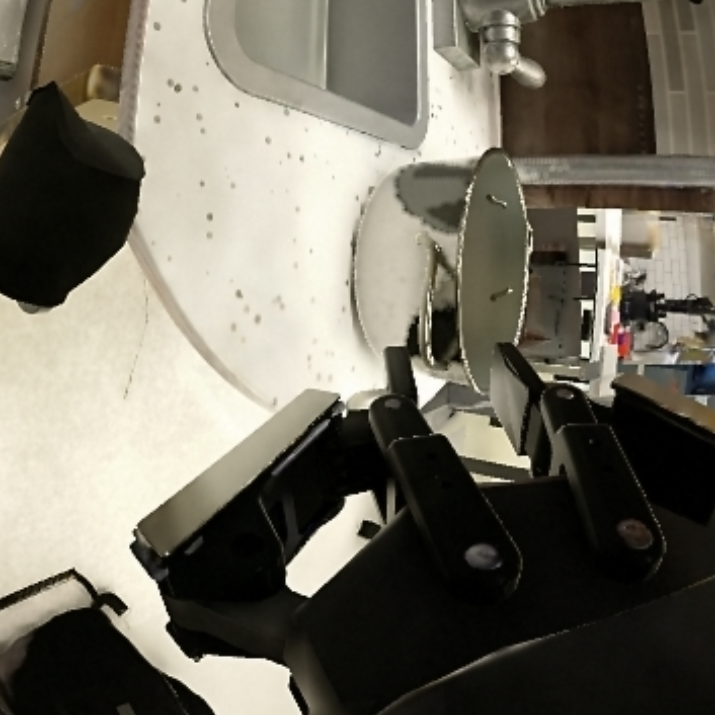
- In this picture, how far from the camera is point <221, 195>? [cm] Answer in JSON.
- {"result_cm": 17.3}
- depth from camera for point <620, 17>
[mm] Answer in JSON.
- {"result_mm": 351}
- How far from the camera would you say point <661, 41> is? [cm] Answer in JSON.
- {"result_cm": 32.1}
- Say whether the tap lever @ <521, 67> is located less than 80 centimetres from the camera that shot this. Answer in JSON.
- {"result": true}
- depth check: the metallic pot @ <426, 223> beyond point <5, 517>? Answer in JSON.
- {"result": false}
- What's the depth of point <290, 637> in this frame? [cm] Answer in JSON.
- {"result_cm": 6.9}
